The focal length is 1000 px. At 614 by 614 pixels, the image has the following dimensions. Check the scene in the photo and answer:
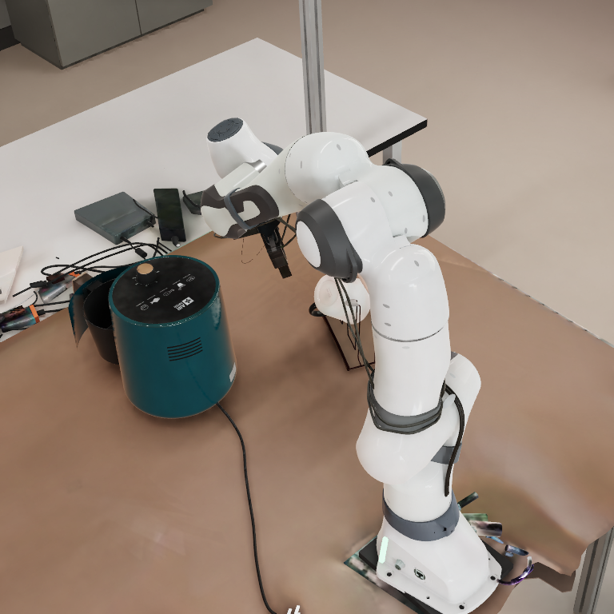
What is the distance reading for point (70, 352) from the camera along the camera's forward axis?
7.212 ft

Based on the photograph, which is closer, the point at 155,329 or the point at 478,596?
the point at 478,596

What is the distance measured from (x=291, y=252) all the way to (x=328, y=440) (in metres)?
0.607

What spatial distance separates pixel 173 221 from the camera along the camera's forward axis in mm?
2495

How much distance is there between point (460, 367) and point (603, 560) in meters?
1.018

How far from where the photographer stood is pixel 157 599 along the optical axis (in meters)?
1.719

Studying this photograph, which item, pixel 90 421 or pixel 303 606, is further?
pixel 90 421

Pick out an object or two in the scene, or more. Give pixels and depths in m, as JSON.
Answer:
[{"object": "big adapter", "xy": [165, 203], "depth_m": 2.557}, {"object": "teal air fryer", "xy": [157, 332], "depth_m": 1.862}, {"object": "flat grey box", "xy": [119, 213], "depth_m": 2.551}]

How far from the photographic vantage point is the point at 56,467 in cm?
195.2

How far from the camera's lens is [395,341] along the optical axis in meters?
1.387

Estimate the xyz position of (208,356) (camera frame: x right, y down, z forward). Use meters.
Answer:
(-0.191, 0.095, 1.943)

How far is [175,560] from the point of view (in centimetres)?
177.6

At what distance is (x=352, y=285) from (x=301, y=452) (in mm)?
368

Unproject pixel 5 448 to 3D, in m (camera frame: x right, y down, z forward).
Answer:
(-0.598, 0.282, 1.995)

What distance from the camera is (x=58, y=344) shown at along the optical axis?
2.220 m

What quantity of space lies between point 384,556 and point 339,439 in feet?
1.039

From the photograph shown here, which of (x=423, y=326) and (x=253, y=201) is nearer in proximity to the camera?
(x=423, y=326)

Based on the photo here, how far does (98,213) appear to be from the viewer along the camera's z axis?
2558 mm
